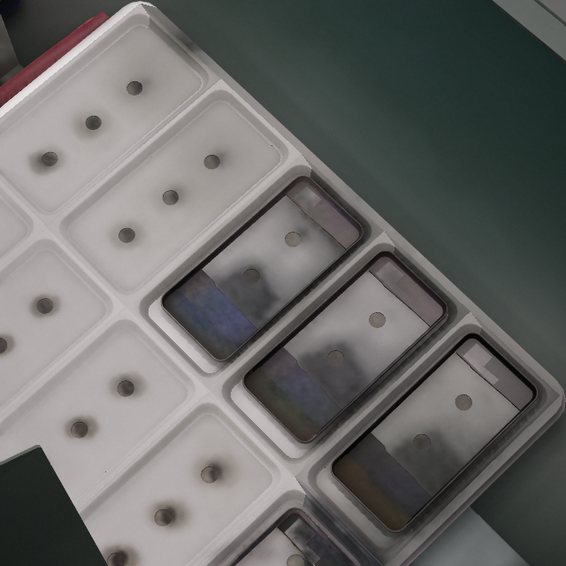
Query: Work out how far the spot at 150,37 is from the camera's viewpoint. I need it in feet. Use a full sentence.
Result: Relative to the camera, the spot at 150,37 sits at a depth of 4.9 ft.
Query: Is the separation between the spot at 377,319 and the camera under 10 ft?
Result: yes
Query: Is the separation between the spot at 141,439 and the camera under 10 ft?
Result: yes
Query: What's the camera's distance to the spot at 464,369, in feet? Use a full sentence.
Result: Looking through the camera, the spot at 464,369 is about 4.5 ft away.
